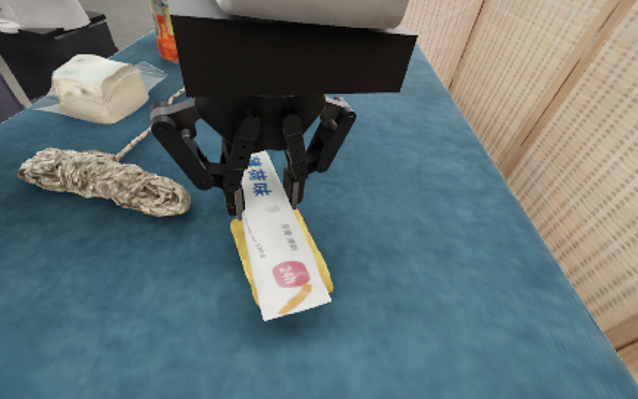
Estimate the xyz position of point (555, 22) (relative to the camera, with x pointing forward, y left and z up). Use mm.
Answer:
(659, -604, 445)

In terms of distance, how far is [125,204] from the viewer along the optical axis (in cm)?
32.4

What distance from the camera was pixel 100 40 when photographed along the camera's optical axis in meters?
0.72

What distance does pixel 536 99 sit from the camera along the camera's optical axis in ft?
2.34

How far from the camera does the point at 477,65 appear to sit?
0.97 metres

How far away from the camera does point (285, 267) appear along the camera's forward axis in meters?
0.22

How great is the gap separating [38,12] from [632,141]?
115.3cm

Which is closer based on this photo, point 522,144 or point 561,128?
point 561,128

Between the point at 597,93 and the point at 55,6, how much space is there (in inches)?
44.00

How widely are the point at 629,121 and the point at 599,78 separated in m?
0.13

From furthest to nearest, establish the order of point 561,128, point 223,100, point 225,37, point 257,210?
1. point 561,128
2. point 257,210
3. point 223,100
4. point 225,37

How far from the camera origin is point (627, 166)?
483 mm

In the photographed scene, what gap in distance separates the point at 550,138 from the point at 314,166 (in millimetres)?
736

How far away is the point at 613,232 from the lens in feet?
1.64

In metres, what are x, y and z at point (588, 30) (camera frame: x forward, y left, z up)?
(0.572, -0.607, 0.376)

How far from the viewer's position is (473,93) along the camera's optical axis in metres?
0.99

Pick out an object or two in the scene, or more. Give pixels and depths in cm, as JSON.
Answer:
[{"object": "white toothpaste tube", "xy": [289, 258], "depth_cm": 22.6}]
